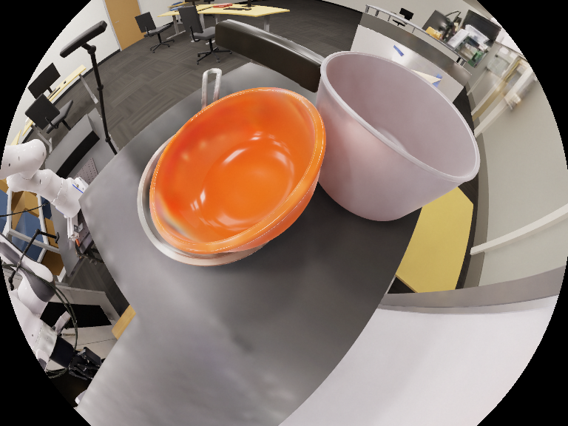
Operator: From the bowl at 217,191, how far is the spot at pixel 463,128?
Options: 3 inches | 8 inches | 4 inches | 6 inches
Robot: 8 inches
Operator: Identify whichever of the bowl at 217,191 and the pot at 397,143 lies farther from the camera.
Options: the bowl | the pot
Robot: the pot
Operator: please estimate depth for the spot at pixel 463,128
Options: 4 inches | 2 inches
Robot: 4 inches
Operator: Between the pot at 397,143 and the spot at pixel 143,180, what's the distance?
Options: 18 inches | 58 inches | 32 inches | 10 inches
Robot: 10 inches
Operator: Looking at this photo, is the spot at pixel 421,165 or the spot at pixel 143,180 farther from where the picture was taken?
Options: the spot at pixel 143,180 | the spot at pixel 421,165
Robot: the spot at pixel 143,180
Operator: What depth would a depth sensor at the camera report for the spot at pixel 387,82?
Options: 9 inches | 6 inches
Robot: 6 inches
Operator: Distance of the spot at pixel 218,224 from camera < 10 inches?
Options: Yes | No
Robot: Yes
